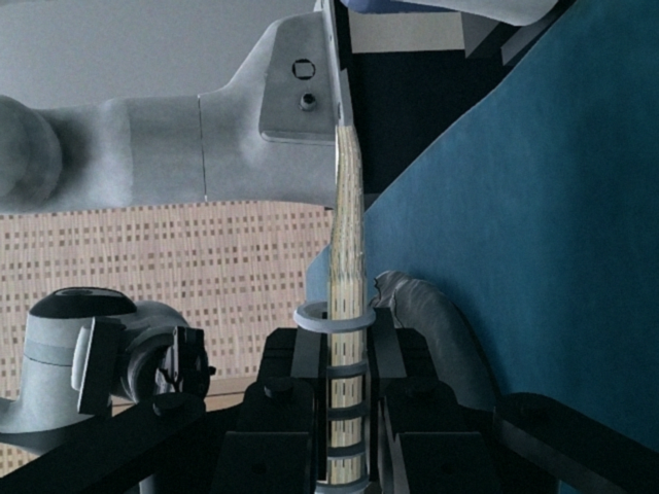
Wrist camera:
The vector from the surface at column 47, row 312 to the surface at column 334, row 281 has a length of 28.0 in.
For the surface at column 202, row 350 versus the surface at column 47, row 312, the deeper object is the surface at column 47, row 312.
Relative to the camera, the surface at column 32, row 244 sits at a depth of 60.9 in.
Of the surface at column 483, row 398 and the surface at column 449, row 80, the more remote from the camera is the surface at column 449, row 80.
